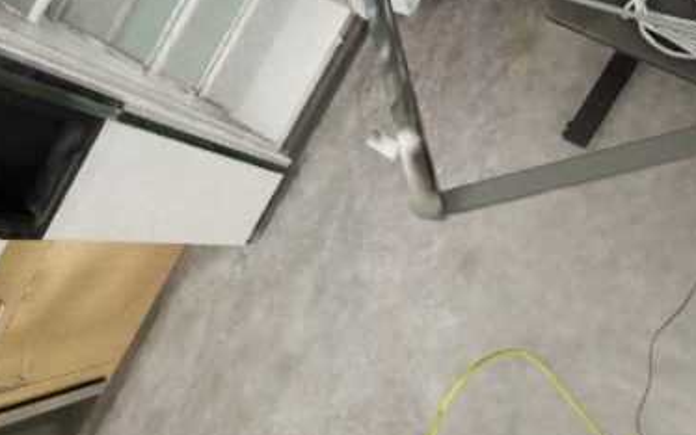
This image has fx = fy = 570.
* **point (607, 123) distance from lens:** 6 feet
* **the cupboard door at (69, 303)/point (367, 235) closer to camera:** the cupboard door at (69, 303)
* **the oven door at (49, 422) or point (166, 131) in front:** point (166, 131)
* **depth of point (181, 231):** 5 feet
